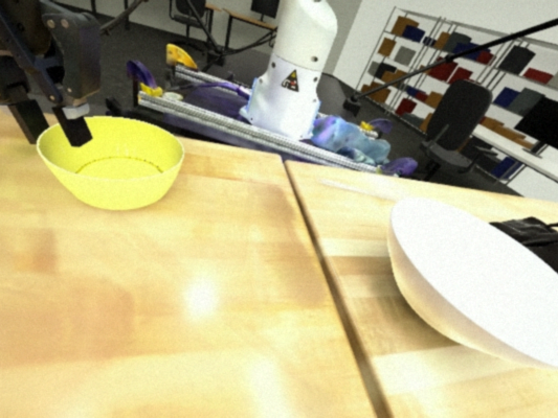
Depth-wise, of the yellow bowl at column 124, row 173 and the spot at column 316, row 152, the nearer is the yellow bowl at column 124, row 173.
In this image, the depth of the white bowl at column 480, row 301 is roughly 10 inches.
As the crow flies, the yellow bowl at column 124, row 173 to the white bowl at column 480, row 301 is 16 inches.
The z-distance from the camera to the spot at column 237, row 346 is 7 inches.
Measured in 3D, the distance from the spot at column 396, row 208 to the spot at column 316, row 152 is 12 inches.
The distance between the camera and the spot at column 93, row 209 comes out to 9 inches.
